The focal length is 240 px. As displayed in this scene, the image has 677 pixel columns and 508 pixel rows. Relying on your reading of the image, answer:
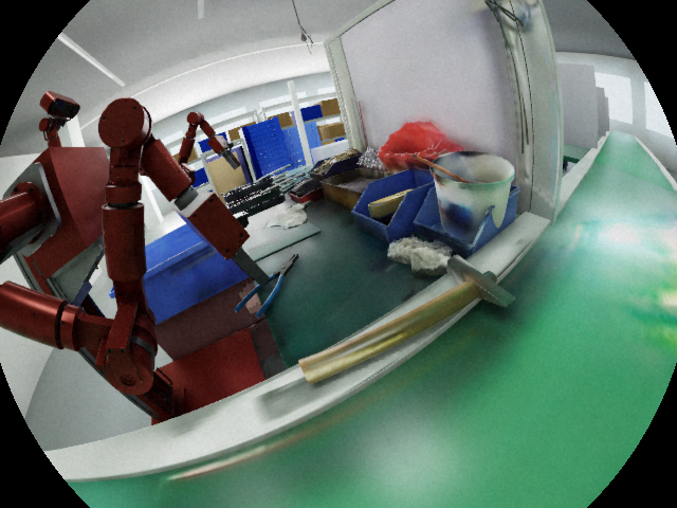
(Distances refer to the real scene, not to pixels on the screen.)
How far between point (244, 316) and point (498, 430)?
1.057m

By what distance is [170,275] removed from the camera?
76.1 centimetres

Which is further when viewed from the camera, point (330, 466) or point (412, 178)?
point (412, 178)

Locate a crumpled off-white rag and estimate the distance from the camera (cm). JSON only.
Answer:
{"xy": [431, 258], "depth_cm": 35.0}

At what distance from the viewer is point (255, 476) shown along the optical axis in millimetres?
150

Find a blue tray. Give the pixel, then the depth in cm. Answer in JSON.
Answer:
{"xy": [431, 216], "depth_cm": 44.8}

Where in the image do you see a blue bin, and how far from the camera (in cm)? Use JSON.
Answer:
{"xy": [420, 182], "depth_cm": 54.8}

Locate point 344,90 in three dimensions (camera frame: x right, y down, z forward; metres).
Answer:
(0.021, -0.595, 0.755)

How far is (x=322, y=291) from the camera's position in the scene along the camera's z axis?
1.215 ft

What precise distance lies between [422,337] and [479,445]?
5.13 inches

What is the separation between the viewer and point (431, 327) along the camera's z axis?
25.0 centimetres

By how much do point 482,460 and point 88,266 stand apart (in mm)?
766

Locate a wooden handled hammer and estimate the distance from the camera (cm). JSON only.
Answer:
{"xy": [409, 321], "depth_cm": 23.9}

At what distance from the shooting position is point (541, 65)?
8.69 inches

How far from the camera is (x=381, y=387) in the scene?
0.707 ft

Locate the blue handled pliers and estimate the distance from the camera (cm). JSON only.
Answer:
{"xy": [284, 269], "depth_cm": 43.4}

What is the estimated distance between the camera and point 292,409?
0.661 ft

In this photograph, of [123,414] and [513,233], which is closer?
[513,233]

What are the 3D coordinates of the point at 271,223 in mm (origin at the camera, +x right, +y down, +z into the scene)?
(-188, -84, 663)

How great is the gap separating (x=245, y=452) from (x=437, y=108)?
2.336ft

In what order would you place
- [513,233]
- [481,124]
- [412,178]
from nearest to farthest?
[513,233] < [481,124] < [412,178]

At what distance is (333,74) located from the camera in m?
0.753
